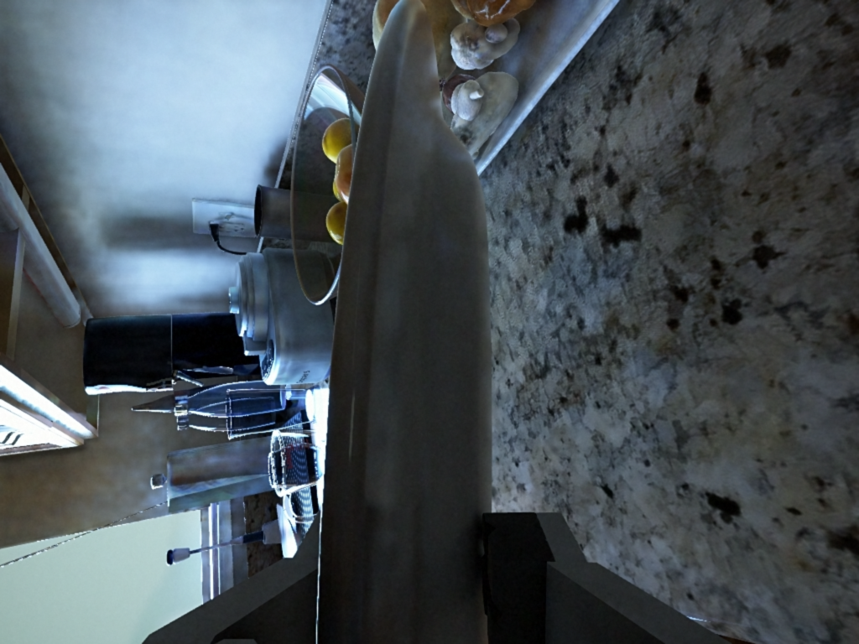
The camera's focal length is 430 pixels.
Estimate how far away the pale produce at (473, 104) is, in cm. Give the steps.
Actual size: about 4.8 cm
Endpoints: (454, 90), (500, 123)
Size in pixels = sqrt((500 - 454)^2 + (123 - 90)^2) = 57 px
Depth = focal length * actual size / size in pixels = 430 * 4.8 / 57 = 36.2 cm
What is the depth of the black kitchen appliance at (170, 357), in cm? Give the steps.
Actual size: about 15.5 cm
Endpoints: (169, 314), (172, 386)
Size in pixels = sqrt((172 - 169)^2 + (386 - 314)^2) = 72 px
Depth = focal length * actual size / size in pixels = 430 * 15.5 / 72 = 92.6 cm
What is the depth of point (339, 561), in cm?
4.3
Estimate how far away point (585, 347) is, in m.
0.319
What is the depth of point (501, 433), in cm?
40.6
